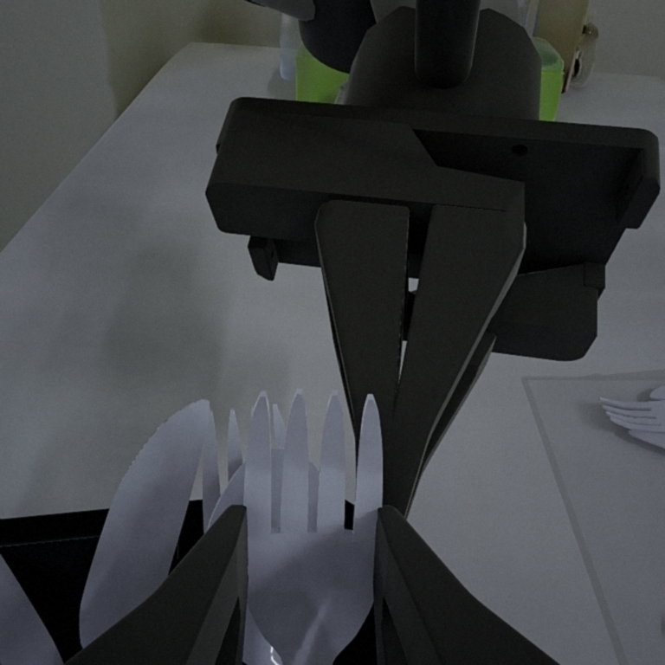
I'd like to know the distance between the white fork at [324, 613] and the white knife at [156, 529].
The segment joining the white fork at [324, 613] and the white knife at [156, 529] has a length of 6 cm.
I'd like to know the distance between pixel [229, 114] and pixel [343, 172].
The segment joining pixel [229, 114] and pixel [343, 172] has a length of 3 cm.
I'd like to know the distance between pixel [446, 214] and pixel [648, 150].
The segment joining pixel [446, 214] and pixel [648, 150] has a length of 5 cm.
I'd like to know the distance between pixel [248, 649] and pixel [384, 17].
The segment joining pixel [248, 649] and pixel [384, 17] has a length of 17 cm.
